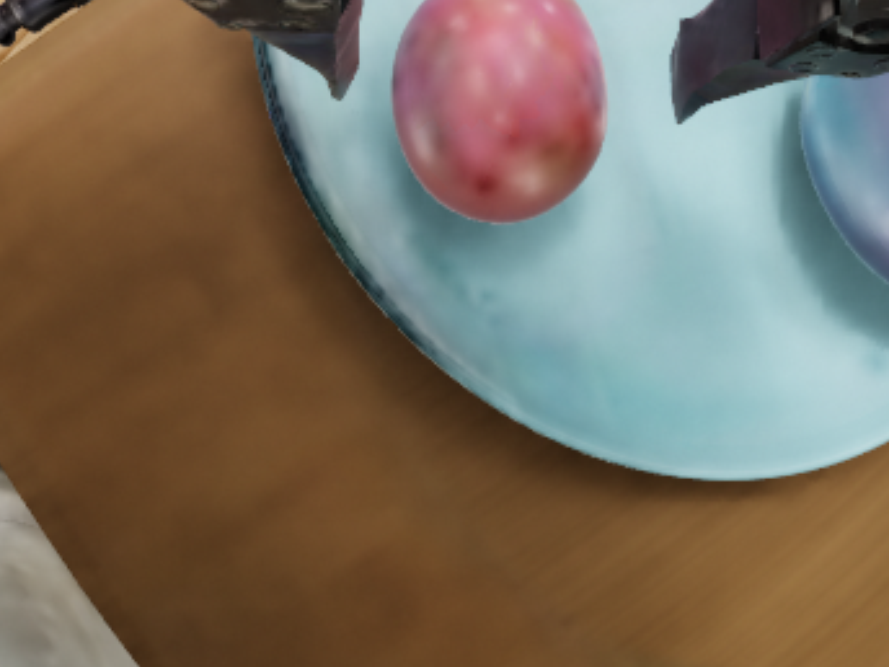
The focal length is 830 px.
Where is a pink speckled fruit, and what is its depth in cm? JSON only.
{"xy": [518, 50], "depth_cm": 17.0}
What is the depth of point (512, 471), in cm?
20.8
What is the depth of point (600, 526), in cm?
20.8
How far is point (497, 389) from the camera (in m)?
0.189
